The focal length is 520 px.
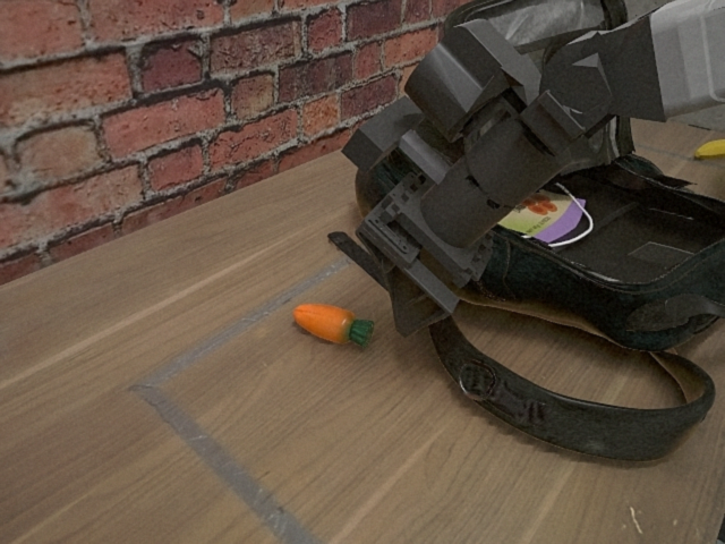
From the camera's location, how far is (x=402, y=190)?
42.7 centimetres

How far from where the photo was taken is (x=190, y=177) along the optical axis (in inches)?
30.49

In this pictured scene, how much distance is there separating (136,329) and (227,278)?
127 millimetres

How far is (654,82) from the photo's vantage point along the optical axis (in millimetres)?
280

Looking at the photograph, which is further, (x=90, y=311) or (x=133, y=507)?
(x=90, y=311)

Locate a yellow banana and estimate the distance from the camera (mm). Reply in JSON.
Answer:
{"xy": [710, 150], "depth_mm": 1010}

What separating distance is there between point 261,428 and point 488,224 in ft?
0.886

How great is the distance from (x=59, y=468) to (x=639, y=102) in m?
0.502

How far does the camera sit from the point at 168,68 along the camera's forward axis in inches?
26.44

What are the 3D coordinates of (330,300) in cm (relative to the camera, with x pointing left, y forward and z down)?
(3.9, 62.5, 3.5)

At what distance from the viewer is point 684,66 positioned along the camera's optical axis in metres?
0.269

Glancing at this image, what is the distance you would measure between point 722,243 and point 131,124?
72.1cm

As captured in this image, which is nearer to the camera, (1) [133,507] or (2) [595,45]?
(2) [595,45]

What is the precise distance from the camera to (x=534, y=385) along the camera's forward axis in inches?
17.76

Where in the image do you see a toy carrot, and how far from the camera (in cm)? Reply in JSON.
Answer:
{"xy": [322, 321], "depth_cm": 54.7}

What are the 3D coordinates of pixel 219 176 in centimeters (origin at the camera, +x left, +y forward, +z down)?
(22.6, 81.6, -15.1)

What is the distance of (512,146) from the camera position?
1.142ft

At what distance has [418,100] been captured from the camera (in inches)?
14.72

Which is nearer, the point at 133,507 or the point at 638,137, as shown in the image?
the point at 133,507
